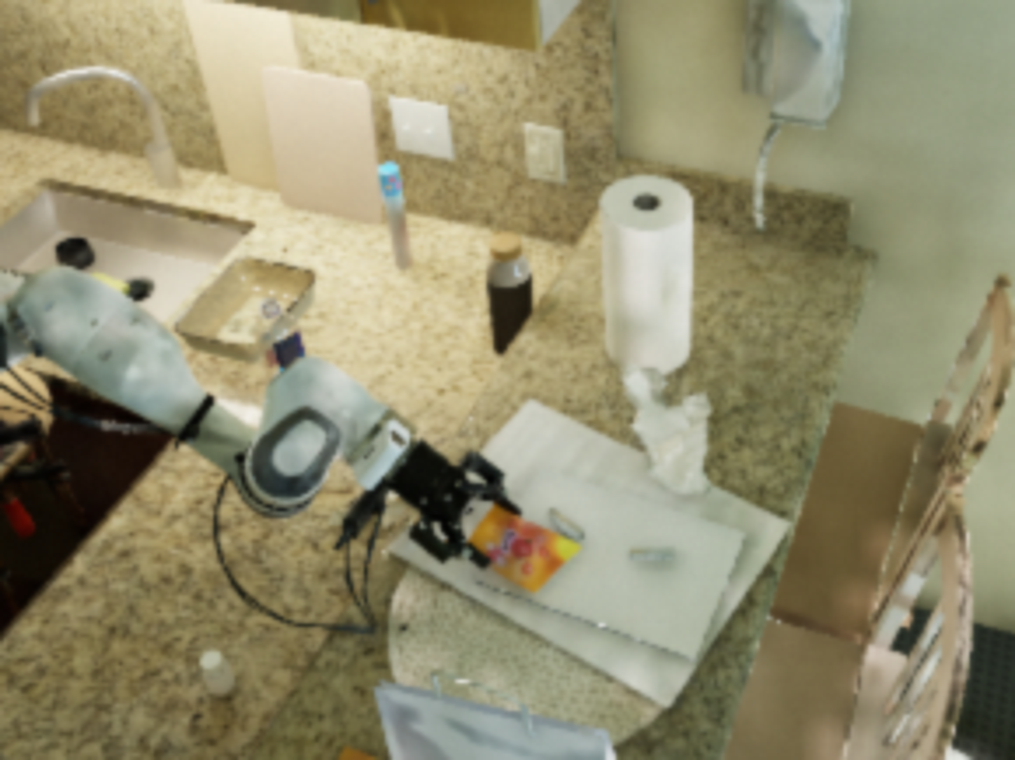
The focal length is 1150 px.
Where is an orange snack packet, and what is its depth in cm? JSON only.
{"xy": [509, 544], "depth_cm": 145.1}
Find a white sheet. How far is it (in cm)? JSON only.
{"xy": [575, 443], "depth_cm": 163.8}
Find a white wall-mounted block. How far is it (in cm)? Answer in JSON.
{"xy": [799, 22], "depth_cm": 170.0}
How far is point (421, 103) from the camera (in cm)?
208.1
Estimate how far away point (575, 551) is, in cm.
147.7
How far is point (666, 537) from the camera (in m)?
1.500
